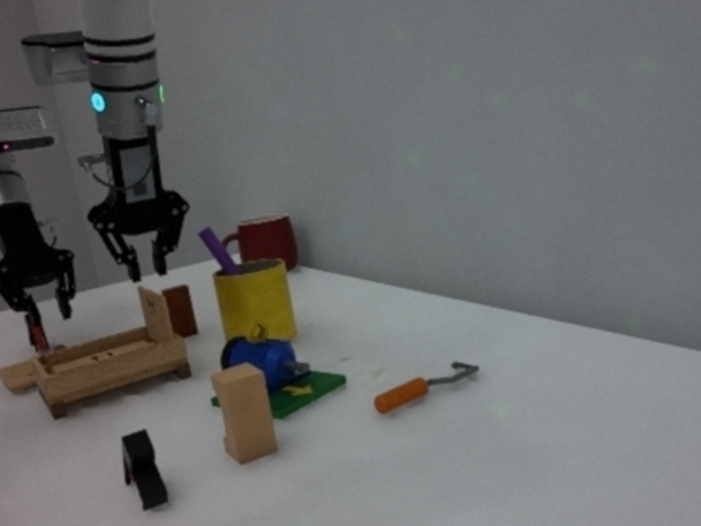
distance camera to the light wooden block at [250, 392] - 52.1 cm
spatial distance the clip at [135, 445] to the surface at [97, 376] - 22.6 cm
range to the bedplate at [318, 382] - 63.6 cm
